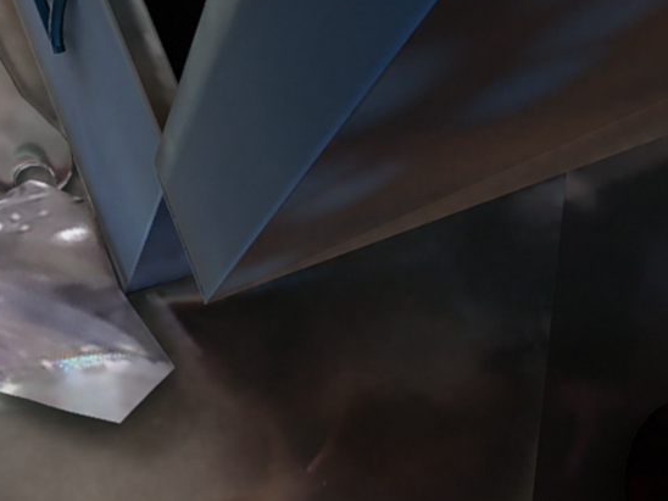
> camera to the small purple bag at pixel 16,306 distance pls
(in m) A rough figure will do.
0.35
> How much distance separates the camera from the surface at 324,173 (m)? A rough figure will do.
0.15
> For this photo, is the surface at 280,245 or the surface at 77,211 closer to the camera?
surface at 280,245
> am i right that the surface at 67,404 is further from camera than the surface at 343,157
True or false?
true
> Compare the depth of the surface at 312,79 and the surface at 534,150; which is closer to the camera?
surface at 312,79
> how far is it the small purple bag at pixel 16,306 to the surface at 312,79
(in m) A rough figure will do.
0.26
